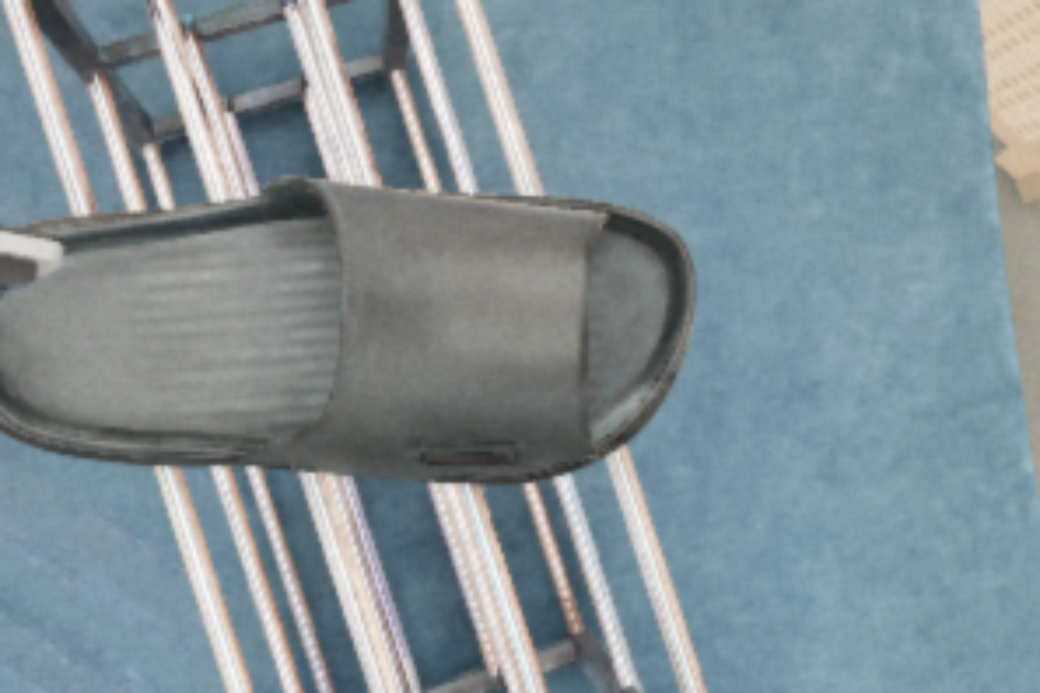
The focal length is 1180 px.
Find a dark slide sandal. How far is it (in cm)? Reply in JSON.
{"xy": [358, 369], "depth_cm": 40.2}
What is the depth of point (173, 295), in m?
0.447
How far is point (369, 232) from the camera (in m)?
0.400
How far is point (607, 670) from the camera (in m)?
0.684
